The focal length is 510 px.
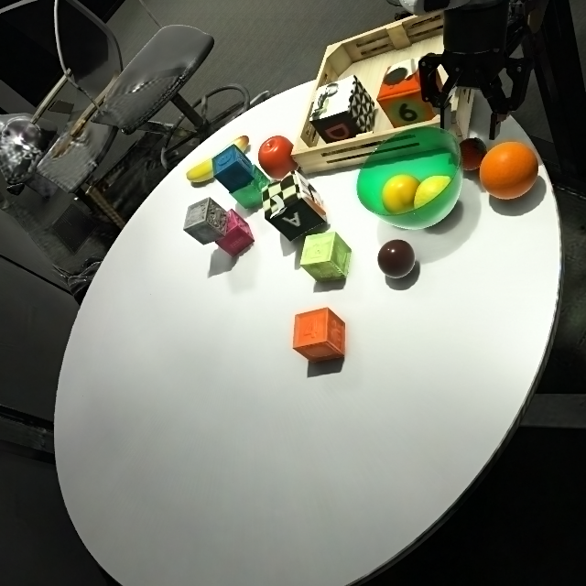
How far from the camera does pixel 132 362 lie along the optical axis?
3.221 feet

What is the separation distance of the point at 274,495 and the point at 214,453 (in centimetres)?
13.1

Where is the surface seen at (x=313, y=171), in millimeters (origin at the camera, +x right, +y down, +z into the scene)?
(38, -225, 948)

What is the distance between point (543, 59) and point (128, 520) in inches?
41.96

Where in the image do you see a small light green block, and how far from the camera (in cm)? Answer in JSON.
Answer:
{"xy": [333, 257], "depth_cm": 76.4}

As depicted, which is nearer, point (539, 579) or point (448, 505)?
point (448, 505)

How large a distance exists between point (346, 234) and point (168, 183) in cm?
58.8

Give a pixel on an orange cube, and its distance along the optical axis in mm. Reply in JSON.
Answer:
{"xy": [324, 334], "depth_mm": 690}

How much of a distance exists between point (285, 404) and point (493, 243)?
1.189ft

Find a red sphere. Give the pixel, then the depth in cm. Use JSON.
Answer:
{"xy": [278, 150], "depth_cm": 92.5}

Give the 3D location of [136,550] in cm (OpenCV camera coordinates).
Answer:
(-23.2, 38.3, 76.0)

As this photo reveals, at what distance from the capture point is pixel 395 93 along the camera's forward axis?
0.80m

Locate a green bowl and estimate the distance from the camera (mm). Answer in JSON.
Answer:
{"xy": [426, 161], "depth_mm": 770}

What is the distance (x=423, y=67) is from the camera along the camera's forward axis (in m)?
0.69

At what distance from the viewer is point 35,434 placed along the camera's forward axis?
111.1cm

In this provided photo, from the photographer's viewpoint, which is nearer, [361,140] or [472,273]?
[472,273]

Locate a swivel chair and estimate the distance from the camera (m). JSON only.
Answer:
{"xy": [124, 101], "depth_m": 2.014}

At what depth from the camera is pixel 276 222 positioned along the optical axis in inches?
33.11

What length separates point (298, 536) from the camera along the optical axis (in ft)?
2.08

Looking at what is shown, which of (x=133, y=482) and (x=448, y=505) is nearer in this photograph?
(x=448, y=505)

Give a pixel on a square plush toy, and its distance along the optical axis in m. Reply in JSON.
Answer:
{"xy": [355, 105], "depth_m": 0.866}

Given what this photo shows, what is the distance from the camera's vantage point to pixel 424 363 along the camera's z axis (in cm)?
65.0

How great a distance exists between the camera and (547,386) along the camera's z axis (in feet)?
4.11
